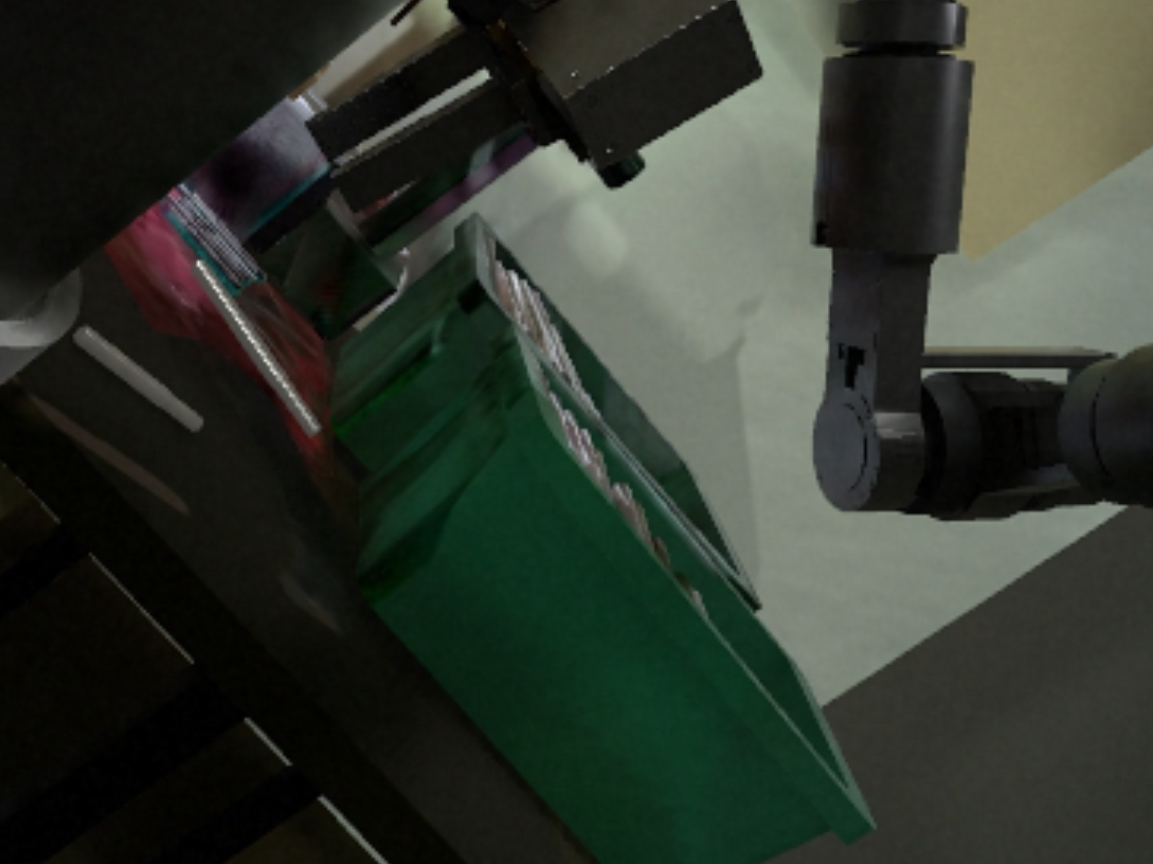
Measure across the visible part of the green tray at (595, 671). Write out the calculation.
Real size ≈ 31.2 cm
Edge pixels: (416, 431), (768, 860)
Size in the image = √((768 - 416)² + (860 - 431)²) = 555 px
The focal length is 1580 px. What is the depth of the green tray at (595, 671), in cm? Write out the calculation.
Distance from the camera = focal length · real size / size in the image = 1580 · 31.2 / 555 = 88.8 cm
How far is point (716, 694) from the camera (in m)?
0.841
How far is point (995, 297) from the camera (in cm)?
121.9
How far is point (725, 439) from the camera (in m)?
1.257
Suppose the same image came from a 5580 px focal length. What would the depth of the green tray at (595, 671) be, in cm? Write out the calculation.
Distance from the camera = focal length · real size / size in the image = 5580 · 31.2 / 555 = 313.7 cm
